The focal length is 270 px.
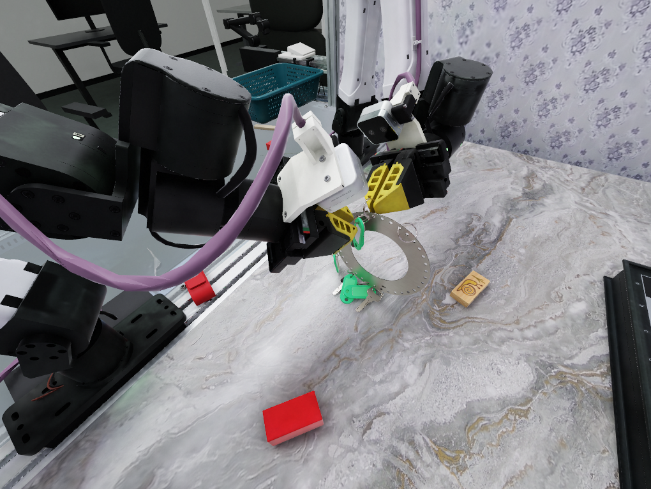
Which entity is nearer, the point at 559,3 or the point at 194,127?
the point at 194,127

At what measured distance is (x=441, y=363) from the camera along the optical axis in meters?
0.347

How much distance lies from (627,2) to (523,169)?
31.5cm

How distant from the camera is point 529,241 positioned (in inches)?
18.94

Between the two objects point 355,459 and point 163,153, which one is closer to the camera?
point 163,153

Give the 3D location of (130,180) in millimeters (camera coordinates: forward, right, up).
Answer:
(188, -136, 44)

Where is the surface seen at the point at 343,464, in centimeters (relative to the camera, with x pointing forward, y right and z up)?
(28.3, 1.8, -23.0)

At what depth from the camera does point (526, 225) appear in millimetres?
510

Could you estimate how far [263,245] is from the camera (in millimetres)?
511

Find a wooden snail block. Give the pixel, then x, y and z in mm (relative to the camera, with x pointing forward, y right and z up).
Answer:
(460, 291), at (404, 202, -71)

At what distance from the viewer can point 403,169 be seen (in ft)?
1.036

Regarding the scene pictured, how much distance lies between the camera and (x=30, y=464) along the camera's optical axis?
0.303 metres

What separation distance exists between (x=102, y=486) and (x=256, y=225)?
32.0cm

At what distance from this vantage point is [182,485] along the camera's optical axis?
27.8 centimetres

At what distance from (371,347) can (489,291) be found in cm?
20.8

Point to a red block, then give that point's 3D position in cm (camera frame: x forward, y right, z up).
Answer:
(288, 427), at (28.2, -3.9, -19.2)

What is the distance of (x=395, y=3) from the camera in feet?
1.173

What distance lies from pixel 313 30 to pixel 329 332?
1341mm

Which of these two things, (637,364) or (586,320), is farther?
(586,320)
